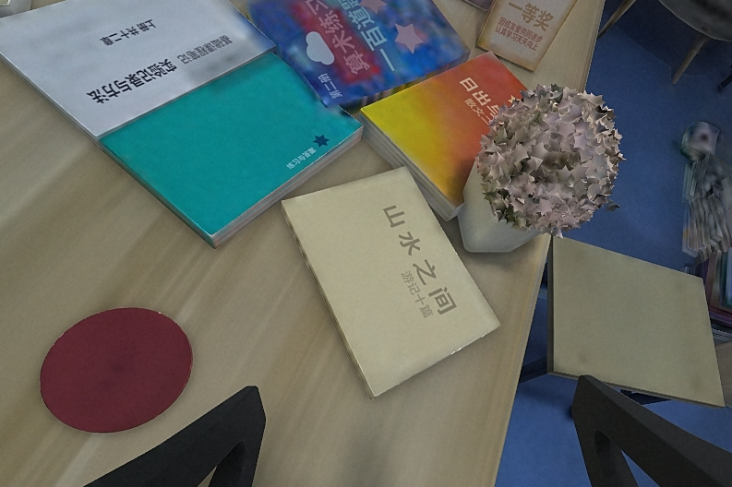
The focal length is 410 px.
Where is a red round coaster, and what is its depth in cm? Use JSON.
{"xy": [103, 377], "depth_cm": 28.8}
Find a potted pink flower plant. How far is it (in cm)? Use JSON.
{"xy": [527, 185], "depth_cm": 31.5}
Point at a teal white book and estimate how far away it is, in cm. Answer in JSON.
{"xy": [247, 110], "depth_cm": 39.3}
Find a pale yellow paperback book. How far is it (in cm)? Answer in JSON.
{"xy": [402, 280], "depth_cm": 37.6}
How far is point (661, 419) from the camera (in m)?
0.09
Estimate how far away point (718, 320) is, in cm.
139.9
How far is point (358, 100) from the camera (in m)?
0.44
